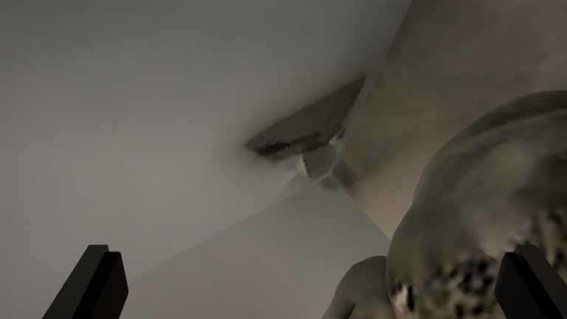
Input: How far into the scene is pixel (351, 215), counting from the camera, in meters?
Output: 1.077m
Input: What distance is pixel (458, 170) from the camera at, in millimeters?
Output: 450mm
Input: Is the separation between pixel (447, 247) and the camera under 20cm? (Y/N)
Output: N
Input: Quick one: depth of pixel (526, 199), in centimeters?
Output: 37.3cm
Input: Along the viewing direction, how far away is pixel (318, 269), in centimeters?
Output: 97.4cm
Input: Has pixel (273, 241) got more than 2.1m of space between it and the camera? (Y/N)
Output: N
